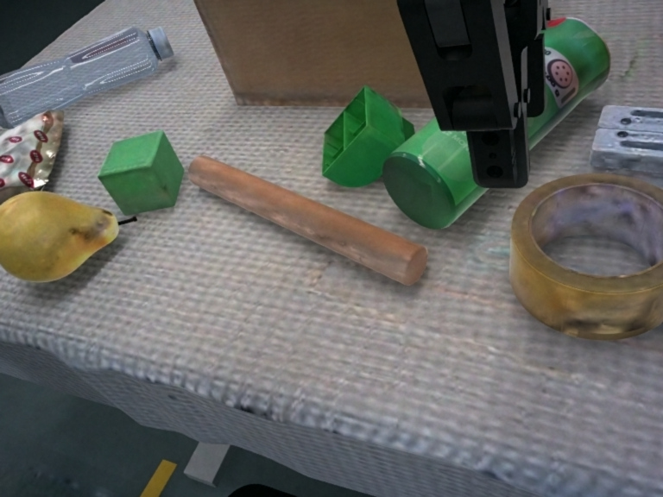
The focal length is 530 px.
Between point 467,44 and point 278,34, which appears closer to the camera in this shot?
point 467,44

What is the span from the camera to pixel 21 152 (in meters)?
0.566

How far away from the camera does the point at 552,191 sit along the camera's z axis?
0.343 metres

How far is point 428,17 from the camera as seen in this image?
14.3 centimetres

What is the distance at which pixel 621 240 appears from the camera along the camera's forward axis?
35.8 cm

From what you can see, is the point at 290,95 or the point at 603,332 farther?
the point at 290,95

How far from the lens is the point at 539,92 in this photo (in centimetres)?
24.1

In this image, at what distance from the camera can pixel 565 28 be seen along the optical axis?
428mm

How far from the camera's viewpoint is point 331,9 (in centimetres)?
47.7

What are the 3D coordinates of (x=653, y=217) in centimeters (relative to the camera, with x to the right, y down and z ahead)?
(19.6, -1.9, 32.3)

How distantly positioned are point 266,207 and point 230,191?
4.6 cm

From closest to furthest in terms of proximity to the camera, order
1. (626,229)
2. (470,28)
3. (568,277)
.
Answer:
(470,28), (568,277), (626,229)

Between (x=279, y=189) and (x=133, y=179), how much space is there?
0.457 ft

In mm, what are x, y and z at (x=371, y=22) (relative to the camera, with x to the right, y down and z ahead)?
(36, -201, 473)

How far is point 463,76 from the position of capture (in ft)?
0.516

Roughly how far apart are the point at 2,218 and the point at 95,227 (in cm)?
6.7

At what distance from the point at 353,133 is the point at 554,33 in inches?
7.09
